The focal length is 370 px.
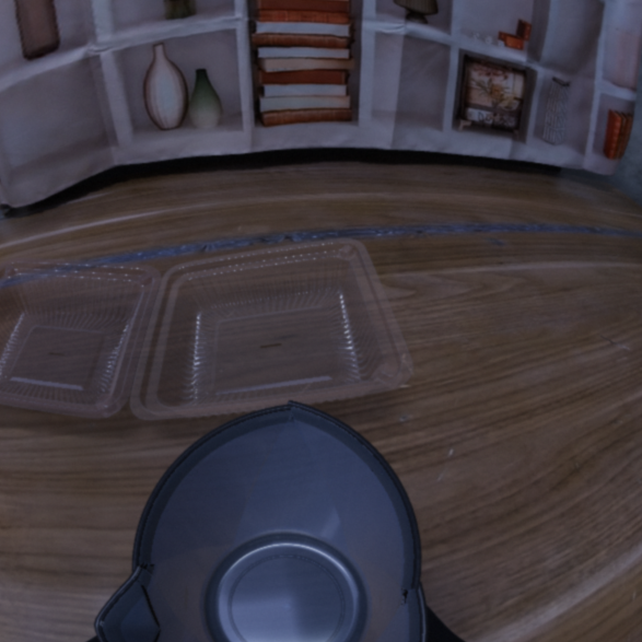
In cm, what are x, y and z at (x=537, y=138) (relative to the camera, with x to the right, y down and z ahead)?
(42.0, -34.8, 55.6)

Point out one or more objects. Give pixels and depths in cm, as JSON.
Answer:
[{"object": "clear clamshell container", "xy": [51, 305], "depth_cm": 23.9}, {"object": "transparent measuring cup", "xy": [241, 527], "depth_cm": 11.9}]

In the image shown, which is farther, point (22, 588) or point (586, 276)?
point (586, 276)

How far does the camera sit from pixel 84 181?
1.618ft

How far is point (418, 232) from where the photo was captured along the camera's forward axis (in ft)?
1.238

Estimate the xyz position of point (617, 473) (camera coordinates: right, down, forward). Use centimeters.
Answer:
(20.6, 10.1, 17.8)

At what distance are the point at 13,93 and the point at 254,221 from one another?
0.392m

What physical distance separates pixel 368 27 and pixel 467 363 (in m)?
0.455

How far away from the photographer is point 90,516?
0.149 metres

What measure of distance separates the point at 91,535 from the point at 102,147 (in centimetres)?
50.1

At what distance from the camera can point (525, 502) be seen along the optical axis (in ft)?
0.558

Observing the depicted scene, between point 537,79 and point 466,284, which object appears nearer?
point 466,284

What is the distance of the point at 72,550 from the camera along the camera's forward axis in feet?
0.435

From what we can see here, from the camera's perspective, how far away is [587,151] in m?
0.573

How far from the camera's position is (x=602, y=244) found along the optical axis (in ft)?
1.373

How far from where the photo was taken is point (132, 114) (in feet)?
1.325

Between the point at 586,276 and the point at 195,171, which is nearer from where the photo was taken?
the point at 586,276

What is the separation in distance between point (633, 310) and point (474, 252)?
0.211 meters
